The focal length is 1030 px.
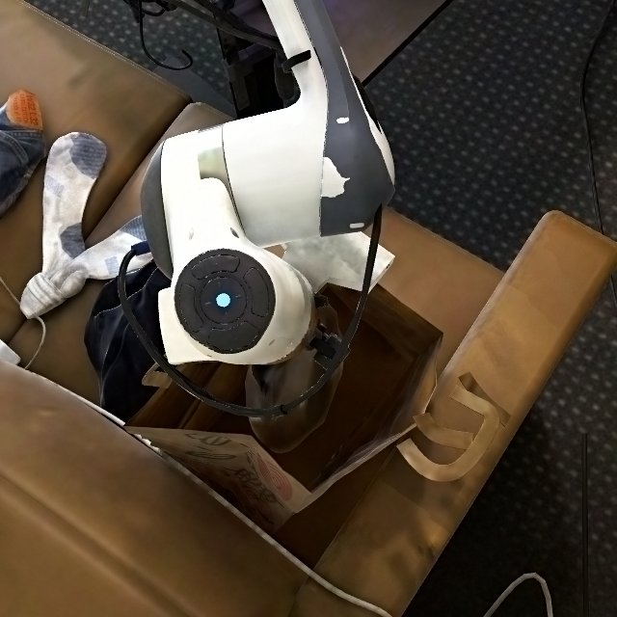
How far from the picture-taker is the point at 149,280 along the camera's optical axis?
1.38 metres

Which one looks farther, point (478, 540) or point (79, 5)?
point (79, 5)

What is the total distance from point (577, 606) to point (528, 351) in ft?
2.48

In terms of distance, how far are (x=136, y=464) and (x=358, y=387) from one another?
1.219 ft

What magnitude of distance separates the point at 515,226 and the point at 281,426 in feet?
3.24

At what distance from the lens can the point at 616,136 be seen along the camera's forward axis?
204.3 cm

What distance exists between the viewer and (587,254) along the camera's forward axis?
3.991ft

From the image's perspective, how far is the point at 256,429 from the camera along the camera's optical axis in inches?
45.67

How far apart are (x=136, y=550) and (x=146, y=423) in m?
0.17

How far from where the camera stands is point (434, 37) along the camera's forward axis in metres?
2.14

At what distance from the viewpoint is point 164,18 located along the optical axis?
215.3cm

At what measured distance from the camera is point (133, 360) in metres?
1.36

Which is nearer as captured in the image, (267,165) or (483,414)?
(267,165)

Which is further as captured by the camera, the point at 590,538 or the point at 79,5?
the point at 79,5

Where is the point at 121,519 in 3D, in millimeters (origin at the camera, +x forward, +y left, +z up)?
(1015, 184, -208)

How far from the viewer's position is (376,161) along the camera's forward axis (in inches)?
28.33

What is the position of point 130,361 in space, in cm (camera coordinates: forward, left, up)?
(136.5, 23.6, -7.0)
